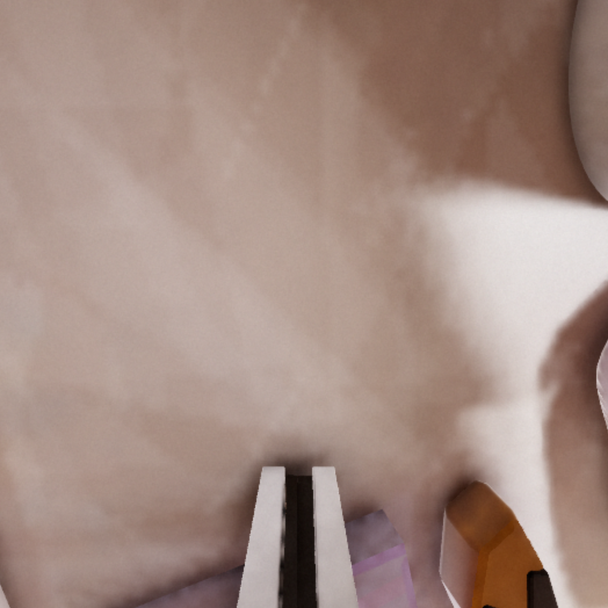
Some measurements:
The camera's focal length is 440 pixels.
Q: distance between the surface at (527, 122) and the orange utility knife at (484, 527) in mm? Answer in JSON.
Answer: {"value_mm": 89}
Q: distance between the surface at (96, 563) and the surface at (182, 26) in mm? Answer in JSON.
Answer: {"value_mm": 89}
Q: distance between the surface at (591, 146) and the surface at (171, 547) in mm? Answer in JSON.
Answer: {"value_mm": 110}
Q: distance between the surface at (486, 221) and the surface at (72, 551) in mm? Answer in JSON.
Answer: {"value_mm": 96}
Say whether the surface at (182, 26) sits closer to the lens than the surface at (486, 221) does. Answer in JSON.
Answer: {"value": true}
